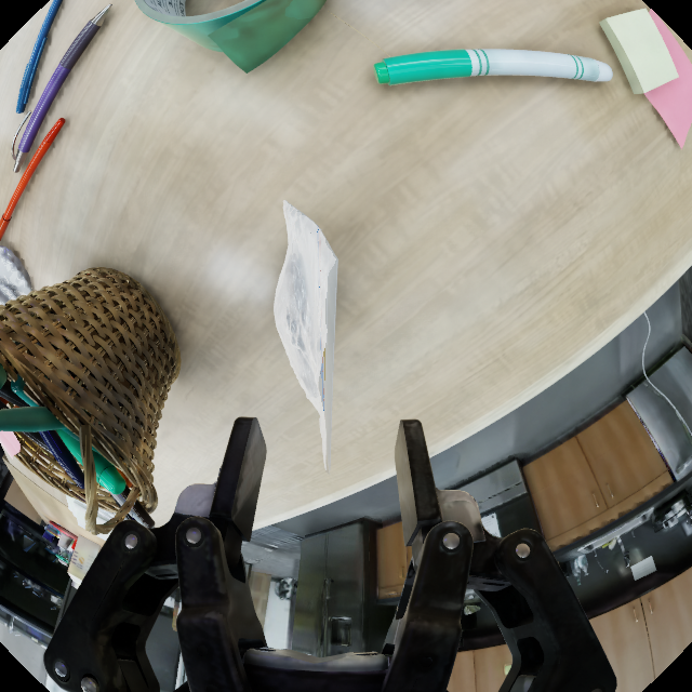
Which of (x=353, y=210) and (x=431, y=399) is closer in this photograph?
(x=353, y=210)

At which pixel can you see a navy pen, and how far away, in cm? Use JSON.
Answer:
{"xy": [64, 453], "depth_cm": 10.5}

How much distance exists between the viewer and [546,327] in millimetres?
194

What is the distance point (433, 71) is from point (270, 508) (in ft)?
1.52

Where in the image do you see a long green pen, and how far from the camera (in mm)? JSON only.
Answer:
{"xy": [26, 414], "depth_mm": 68}

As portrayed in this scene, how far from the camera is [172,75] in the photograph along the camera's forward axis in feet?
0.35

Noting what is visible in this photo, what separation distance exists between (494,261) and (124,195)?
0.761ft

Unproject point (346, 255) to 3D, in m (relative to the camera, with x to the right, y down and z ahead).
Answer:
(0.000, -0.051, 0.172)

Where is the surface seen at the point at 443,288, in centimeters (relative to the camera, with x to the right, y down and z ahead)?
(5.9, -3.5, 18.1)

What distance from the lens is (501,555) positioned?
0.06 m

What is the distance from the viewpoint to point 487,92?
111mm

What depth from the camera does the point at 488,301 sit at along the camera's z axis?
0.606 feet

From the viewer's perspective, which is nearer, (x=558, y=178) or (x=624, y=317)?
(x=558, y=178)

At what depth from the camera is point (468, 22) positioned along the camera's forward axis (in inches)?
3.44

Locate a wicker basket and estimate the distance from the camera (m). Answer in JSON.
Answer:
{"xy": [97, 300], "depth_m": 0.145}

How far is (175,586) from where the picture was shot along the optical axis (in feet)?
0.21

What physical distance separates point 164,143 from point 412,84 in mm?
136

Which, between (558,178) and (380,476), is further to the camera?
(380,476)

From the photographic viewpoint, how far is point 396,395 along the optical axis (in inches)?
9.28

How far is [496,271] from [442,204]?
0.06 meters
